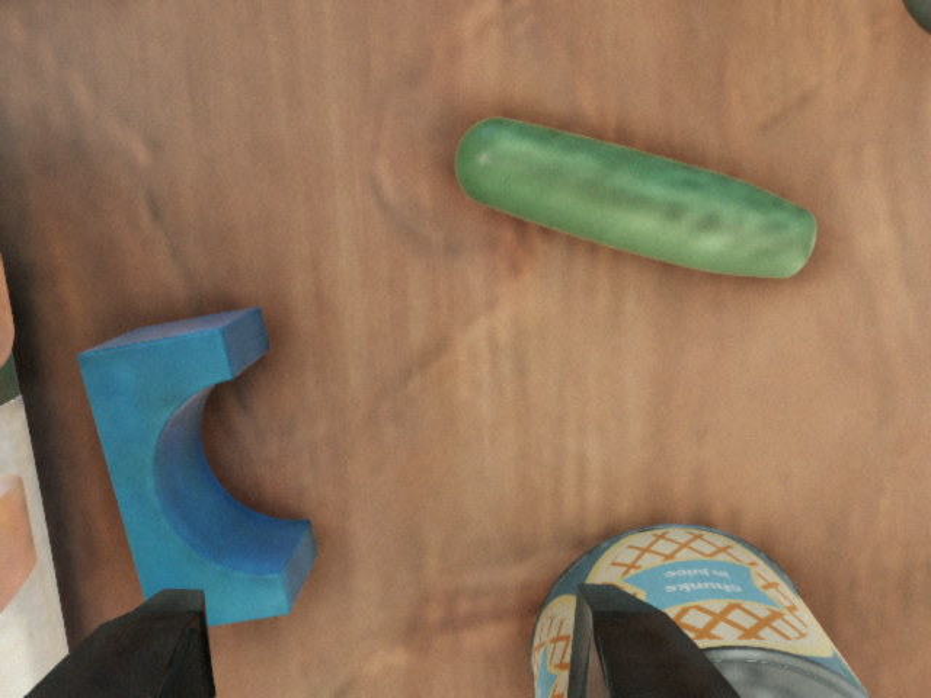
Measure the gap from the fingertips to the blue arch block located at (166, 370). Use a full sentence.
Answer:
Measured from the fingertips, the blue arch block located at (166, 370) is 7.5 cm away.
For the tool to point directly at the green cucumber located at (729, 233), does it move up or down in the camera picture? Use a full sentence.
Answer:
For pointing at the green cucumber located at (729, 233), the required shift in the wrist image is up.
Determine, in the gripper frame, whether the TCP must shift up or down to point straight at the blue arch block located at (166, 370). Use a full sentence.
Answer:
For pointing at the blue arch block located at (166, 370), the required vertical shift in gripper coordinates is up.
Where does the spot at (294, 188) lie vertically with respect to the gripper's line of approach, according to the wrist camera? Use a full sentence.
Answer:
In the wrist view, the vertical jog that puts the tool tip in line with the spot at (294, 188) is 5.8 cm up.
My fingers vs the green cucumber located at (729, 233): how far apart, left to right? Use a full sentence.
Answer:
The left-right offset of the green cucumber located at (729, 233) with respect to the end effector is 6.0 cm right.
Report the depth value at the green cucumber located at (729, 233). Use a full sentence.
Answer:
Relative to the camera, the green cucumber located at (729, 233) sits at a depth of 16.5 cm.
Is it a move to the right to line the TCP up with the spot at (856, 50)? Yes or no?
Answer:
yes
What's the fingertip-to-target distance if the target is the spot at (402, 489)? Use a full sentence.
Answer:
From the end effector fingertips to the spot at (402, 489) it is 7.7 cm.
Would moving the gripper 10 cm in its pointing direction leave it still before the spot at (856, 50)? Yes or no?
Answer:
no
